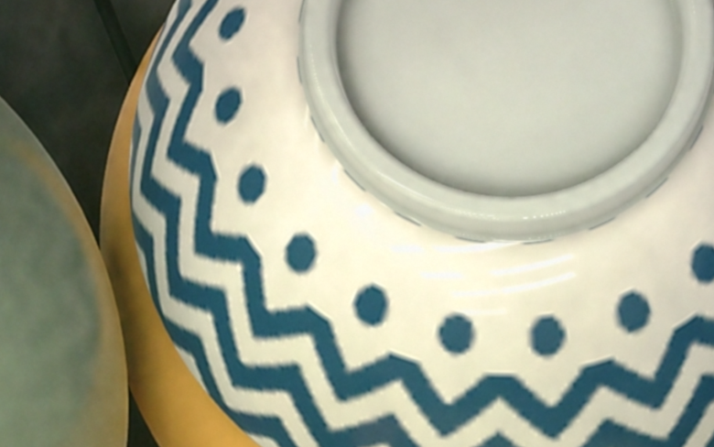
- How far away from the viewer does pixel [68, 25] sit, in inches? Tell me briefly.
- Seen from the camera, pixel [68, 25] lies at a depth of 21.7 inches.
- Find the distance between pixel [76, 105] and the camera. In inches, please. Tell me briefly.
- Measured from the camera, pixel [76, 105] is 21.7 inches away.
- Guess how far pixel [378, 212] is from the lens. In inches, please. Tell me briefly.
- The estimated depth of pixel [378, 212] from the camera is 17.6 inches.
